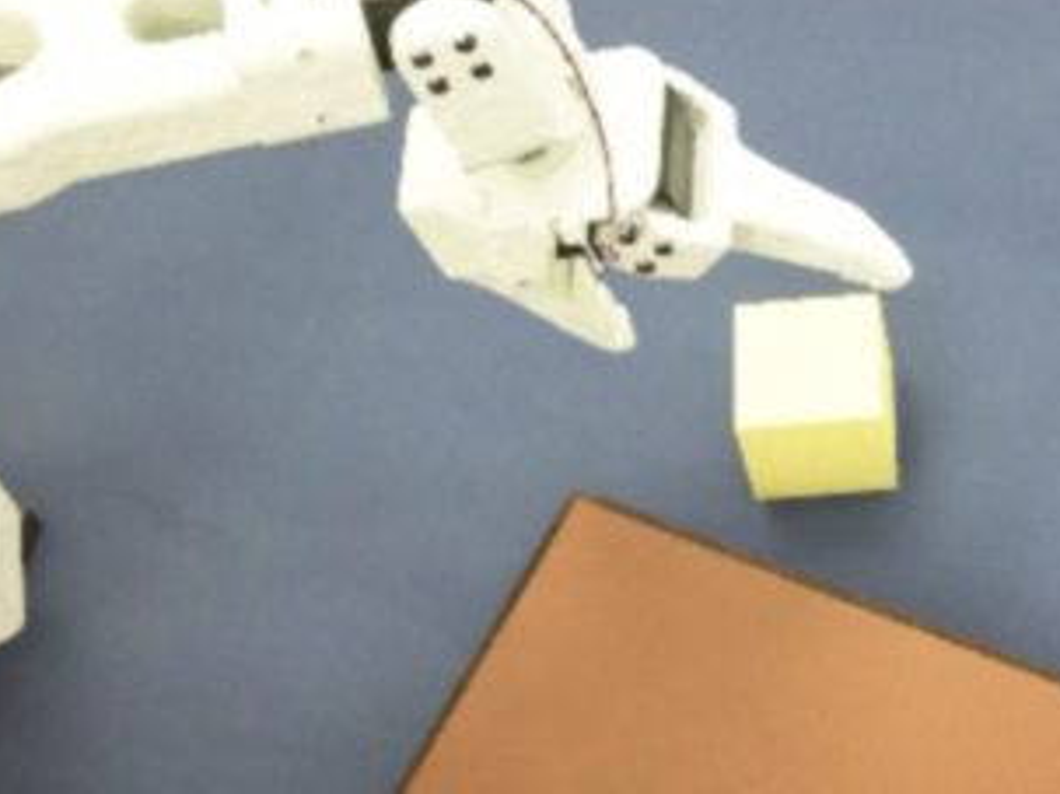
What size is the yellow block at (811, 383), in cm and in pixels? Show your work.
True size: about 5.4 cm
Endpoints: (805, 301), (821, 492)
Size in the image = sqrt((821 - 805)^2 + (492 - 301)^2) = 192 px
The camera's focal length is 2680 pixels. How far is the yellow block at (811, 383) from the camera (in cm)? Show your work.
Distance from the camera = focal length * true size / size in the image = 2680 * 5.4 / 192 = 75.4 cm
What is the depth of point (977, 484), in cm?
75.4
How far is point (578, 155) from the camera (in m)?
0.634
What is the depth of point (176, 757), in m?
0.731
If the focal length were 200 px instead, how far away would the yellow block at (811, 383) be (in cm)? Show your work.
Distance from the camera = focal length * true size / size in the image = 200 * 5.4 / 192 = 5.6 cm
